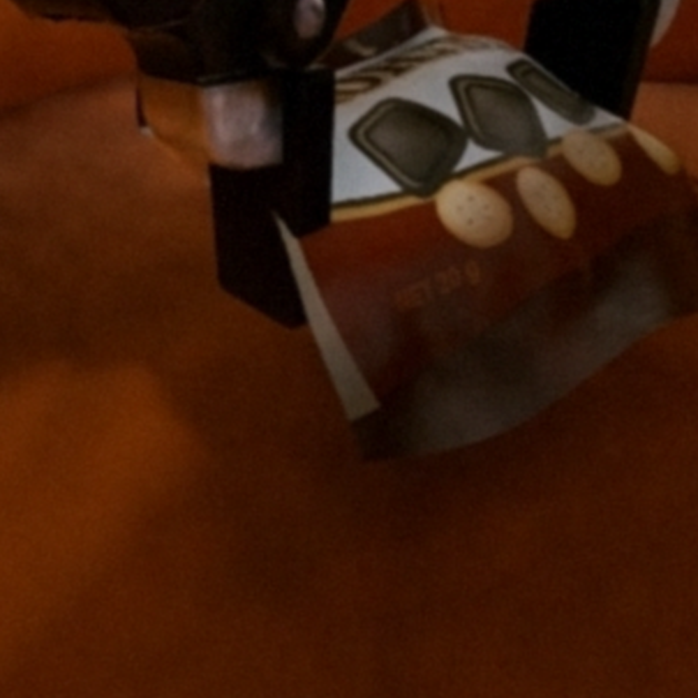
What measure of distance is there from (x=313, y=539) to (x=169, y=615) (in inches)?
1.02

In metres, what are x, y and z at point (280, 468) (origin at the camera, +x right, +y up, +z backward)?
(-0.014, -0.022, -0.117)

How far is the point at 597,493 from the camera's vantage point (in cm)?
11.9

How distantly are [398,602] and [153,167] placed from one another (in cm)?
21.7

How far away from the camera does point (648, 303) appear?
0.111 m

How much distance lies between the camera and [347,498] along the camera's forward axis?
0.370 feet

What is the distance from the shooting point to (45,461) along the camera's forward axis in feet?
0.372

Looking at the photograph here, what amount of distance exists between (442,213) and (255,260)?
29 millimetres

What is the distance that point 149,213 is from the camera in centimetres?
21.7

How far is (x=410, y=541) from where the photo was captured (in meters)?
0.106

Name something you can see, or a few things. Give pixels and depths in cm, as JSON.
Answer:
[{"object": "snack wrapper", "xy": [440, 308], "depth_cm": 9.8}]

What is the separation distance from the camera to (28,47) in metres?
0.351

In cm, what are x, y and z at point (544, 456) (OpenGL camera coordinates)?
(3.2, -1.9, -12.6)

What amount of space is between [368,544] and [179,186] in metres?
0.179

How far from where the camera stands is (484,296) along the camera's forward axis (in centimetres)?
10.1
